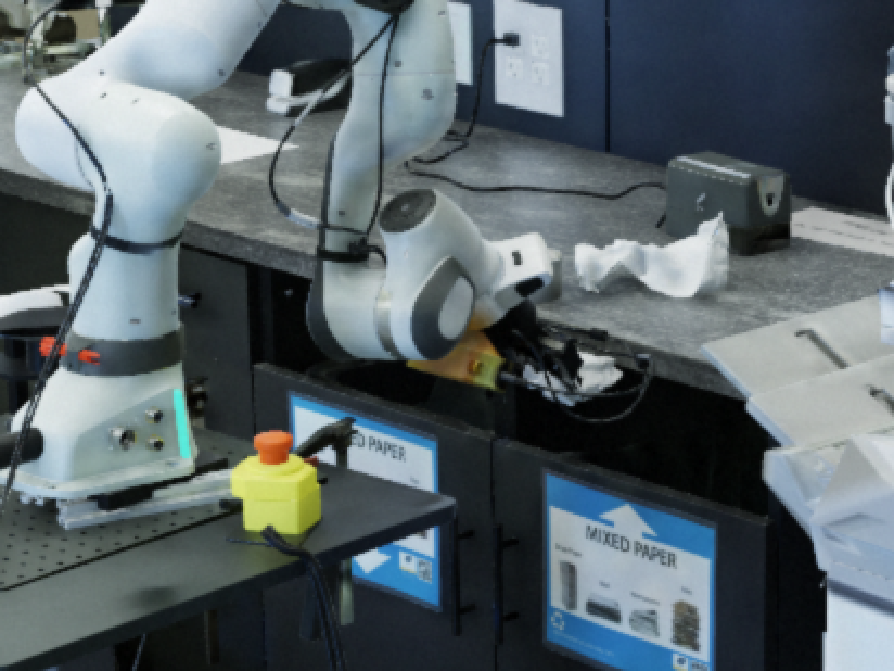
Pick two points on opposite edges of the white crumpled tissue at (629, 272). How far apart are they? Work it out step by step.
Physical size ≈ 18.8 cm
Endpoints: (577, 284), (726, 251)
Size in pixels = sqrt((726 - 577)^2 + (284 - 251)^2) = 153 px
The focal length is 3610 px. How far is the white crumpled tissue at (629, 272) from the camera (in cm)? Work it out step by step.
Distance from the camera = focal length * physical size / size in pixels = 3610 * 18.8 / 153 = 443.6 cm
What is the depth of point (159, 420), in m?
3.695
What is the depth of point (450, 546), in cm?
446.5
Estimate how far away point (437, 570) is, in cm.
454.8
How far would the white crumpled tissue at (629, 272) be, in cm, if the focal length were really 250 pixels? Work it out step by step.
Distance from the camera = focal length * physical size / size in pixels = 250 * 18.8 / 153 = 30.7 cm
